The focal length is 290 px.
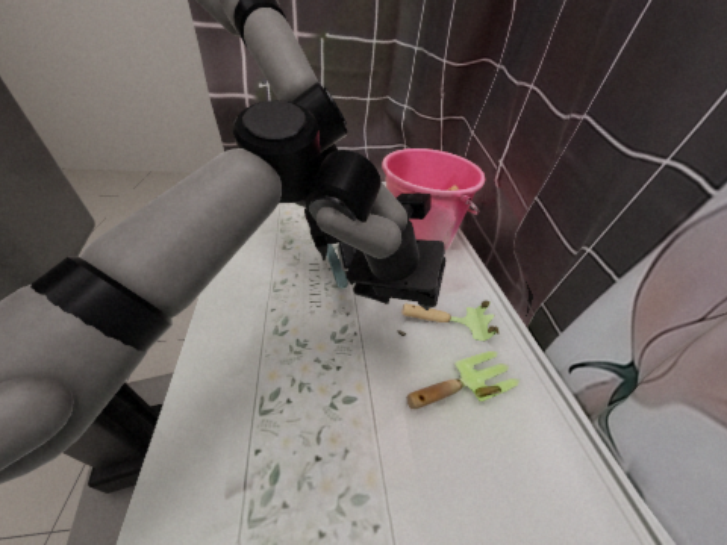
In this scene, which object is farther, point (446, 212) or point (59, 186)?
point (446, 212)

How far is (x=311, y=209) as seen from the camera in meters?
0.248

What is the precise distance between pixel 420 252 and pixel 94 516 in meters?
0.974

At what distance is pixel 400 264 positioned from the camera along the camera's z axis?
0.287 metres

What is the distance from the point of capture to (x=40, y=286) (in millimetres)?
144

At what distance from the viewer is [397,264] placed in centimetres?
28.6

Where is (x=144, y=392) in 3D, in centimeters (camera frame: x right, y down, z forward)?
(-65.3, 36.2, 90.0)

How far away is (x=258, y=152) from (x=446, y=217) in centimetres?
42.4

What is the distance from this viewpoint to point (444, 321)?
1.614ft

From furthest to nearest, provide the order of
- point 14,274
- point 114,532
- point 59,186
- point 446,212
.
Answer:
point 114,532, point 446,212, point 59,186, point 14,274

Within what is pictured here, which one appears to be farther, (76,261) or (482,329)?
(482,329)

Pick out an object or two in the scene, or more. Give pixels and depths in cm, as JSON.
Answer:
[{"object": "green hand fork", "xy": [433, 394], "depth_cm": 38.4}, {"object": "green hand rake", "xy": [477, 323], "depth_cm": 50.2}]

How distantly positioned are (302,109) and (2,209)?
30.9 centimetres

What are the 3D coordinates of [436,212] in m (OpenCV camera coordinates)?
(0.148, -0.117, 0.544)

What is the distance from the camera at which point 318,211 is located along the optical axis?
24.3 cm

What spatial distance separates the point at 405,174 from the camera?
2.200 feet

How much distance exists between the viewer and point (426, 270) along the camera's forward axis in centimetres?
30.5

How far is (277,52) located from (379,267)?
28.0 cm
